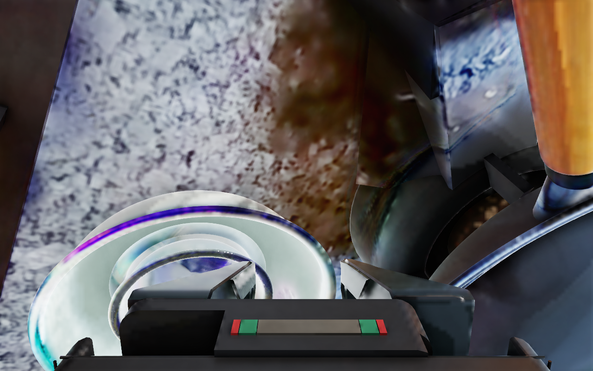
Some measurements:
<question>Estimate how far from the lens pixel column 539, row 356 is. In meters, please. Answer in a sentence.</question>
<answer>The range from the camera to pixel column 539, row 356 is 0.089 m.</answer>
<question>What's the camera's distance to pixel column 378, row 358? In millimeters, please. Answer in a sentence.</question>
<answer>Relative to the camera, pixel column 378, row 358 sits at a depth of 89 mm.</answer>
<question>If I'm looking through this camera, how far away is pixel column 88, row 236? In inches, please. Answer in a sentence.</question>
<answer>The estimated depth of pixel column 88, row 236 from the camera is 13.6 in.</answer>
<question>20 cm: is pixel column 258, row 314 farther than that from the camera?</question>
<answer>no</answer>
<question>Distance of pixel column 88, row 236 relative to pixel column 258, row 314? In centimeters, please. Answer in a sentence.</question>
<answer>The direct distance between pixel column 258, row 314 and pixel column 88, row 236 works out to 28.9 cm.</answer>
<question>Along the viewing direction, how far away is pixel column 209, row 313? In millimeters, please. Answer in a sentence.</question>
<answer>From the viewpoint of this photo, pixel column 209, row 313 is 103 mm away.</answer>
